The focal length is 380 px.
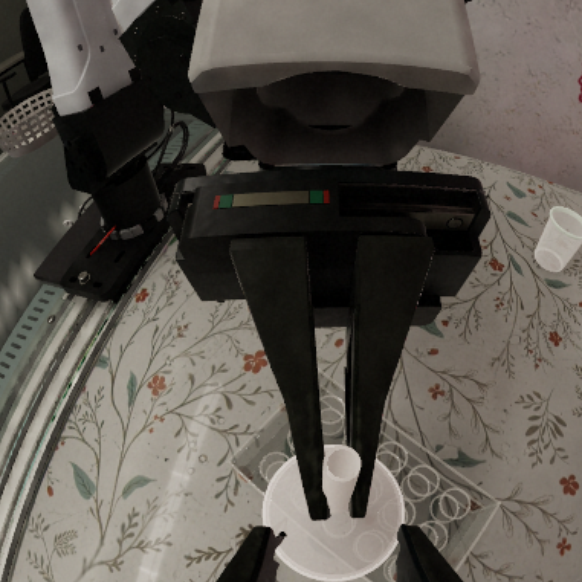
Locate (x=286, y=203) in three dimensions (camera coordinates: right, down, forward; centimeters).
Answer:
(-0.2, -2.5, 10.6)

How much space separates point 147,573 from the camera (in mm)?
182

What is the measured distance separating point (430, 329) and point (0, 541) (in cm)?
38.9

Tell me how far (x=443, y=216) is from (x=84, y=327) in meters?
0.313

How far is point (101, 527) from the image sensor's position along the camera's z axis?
0.202 metres

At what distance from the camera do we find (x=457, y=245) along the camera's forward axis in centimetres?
13.2

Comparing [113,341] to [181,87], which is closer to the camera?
[181,87]

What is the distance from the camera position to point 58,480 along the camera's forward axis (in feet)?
0.733

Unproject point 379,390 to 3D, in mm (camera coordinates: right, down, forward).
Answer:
(23, 25, 94)

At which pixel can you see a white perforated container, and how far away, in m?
(16, 142), 0.553 m

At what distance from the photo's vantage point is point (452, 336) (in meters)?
0.275

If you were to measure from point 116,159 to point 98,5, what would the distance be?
0.414ft

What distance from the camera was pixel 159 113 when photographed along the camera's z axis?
0.288 m

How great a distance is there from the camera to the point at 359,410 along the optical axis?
94mm

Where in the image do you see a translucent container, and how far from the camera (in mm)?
[564, 232], 273 mm

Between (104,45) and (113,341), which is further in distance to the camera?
(113,341)

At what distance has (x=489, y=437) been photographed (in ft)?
0.725

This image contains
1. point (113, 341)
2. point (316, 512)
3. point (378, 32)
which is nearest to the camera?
point (378, 32)

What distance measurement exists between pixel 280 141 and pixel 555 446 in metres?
0.273
